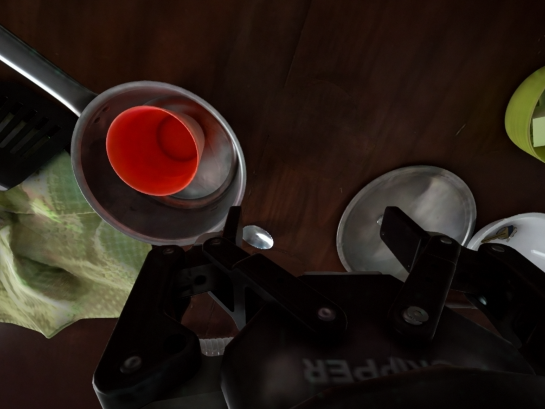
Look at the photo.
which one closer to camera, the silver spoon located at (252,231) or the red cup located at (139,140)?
the red cup
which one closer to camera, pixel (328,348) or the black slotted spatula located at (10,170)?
pixel (328,348)
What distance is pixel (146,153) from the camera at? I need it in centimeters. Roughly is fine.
about 28cm
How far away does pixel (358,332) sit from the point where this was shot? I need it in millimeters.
about 75mm
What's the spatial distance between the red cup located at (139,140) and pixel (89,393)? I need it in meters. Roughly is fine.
about 0.49m
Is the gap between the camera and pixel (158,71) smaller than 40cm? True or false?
true
